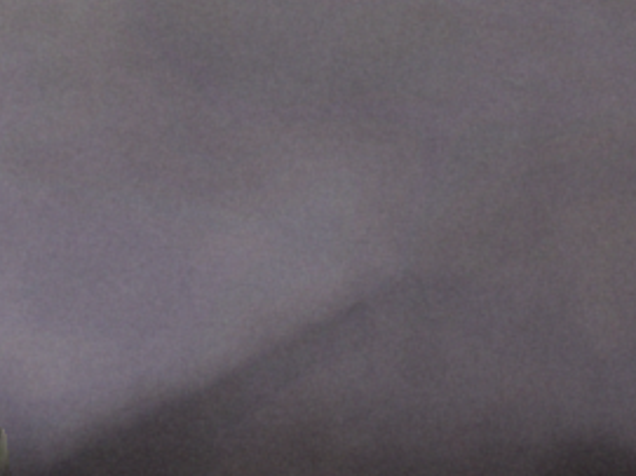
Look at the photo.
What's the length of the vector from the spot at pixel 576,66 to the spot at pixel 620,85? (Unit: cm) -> 0.9 centimeters.
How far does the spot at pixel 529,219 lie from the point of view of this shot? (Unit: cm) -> 22.0 centimeters.
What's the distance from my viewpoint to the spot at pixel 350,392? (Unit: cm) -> 19.2 centimeters.
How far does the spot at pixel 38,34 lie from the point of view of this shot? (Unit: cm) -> 25.7 centimeters.
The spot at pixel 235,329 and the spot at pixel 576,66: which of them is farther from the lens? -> The spot at pixel 576,66.
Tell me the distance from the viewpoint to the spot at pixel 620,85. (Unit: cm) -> 24.7 centimeters.
